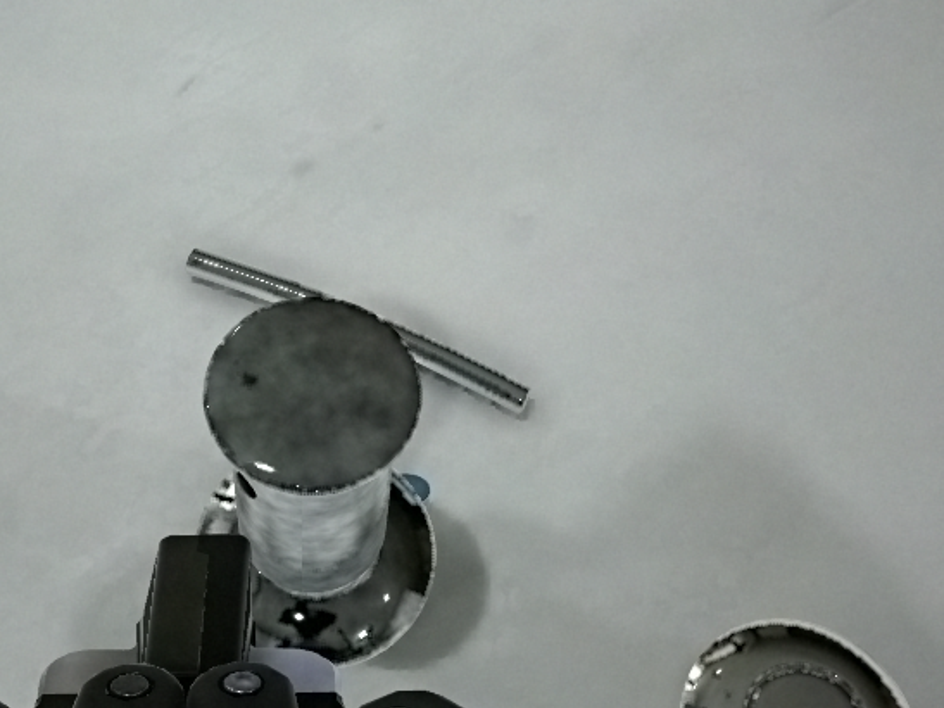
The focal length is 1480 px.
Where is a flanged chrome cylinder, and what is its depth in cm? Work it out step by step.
Location: (328, 404)
Edges: (231, 467), (420, 411)
Span in pixels = sqrt((420 - 231)**2 + (467 - 411)**2) = 197 px
Actual span ~ 3.4 cm
Distance = focal length * actual span / span in pixels = 1480 * 3.4 / 197 = 25.5 cm
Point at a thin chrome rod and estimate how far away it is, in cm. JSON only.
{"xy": [432, 360], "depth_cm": 33.8}
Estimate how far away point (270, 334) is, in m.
0.260
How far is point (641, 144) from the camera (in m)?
0.378
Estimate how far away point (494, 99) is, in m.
0.386
